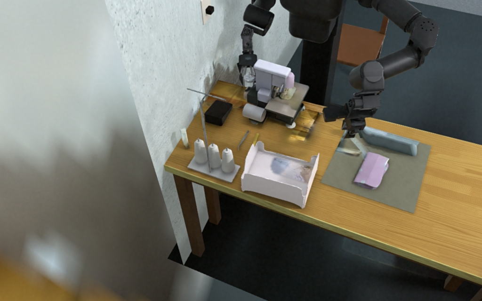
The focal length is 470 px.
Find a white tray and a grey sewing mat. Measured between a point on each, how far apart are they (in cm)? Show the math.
White tray: pixel (296, 190), depth: about 163.9 cm
Grey sewing mat: pixel (397, 188), depth: about 175.3 cm
Gap in the image plane: about 39.1 cm
Depth gap = 175.3 - 163.9 = 11.4 cm
Total distance = sqrt(gap in the image plane^2 + depth gap^2) = sqrt(39.1^2 + 11.4^2) = 40.7 cm
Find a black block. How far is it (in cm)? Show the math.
Position in the image: (214, 117)
Edge pixels: (209, 107), (226, 117)
Apparent size = sqrt((226 - 209)^2 + (117 - 107)^2) = 20 px
Real size: about 8.6 cm
Distance from the camera = focal length * real size / apparent size = 470 * 8.6 / 20 = 202.1 cm
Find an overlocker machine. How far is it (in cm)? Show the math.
Position in the image: (264, 92)
Edge pixels: (245, 89), (302, 101)
Apparent size = sqrt((302 - 245)^2 + (101 - 89)^2) = 58 px
Real size: about 24.5 cm
Distance from the camera = focal length * real size / apparent size = 470 * 24.5 / 58 = 198.5 cm
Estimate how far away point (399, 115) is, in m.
3.071
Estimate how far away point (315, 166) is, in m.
1.694
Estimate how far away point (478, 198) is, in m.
1.717
